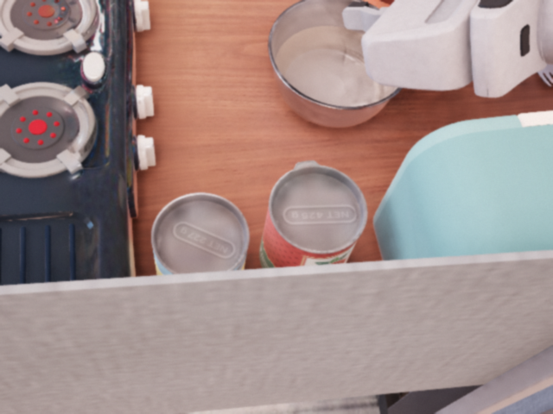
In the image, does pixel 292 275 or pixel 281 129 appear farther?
pixel 281 129

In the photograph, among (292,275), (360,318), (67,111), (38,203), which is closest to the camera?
(292,275)

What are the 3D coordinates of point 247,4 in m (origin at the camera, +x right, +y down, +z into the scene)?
(-0.027, -0.189, 0.624)

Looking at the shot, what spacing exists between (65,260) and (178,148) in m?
0.14

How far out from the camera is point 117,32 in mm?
535

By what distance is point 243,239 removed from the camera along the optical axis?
18.06 inches

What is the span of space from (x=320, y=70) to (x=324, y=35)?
34 millimetres

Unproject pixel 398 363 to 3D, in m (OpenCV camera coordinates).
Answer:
(0.086, 0.110, 0.469)

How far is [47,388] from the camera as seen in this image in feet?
1.38

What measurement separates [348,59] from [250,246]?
206mm

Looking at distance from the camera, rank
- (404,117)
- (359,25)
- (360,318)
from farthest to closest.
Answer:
(404,117)
(359,25)
(360,318)

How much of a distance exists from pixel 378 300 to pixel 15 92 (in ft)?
1.06

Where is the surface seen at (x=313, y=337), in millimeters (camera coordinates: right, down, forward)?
(21, 75, 383)

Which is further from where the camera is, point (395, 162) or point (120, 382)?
point (395, 162)

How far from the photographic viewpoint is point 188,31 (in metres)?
0.60

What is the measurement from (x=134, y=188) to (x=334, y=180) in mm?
146

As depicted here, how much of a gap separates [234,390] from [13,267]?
17.8 centimetres

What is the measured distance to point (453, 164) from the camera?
388 millimetres

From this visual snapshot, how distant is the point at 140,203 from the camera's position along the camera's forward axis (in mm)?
519

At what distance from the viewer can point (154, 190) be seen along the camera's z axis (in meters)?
0.53

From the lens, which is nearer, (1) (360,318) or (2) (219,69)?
(1) (360,318)

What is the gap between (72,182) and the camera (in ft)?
1.54

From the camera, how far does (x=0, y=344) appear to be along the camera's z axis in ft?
1.08
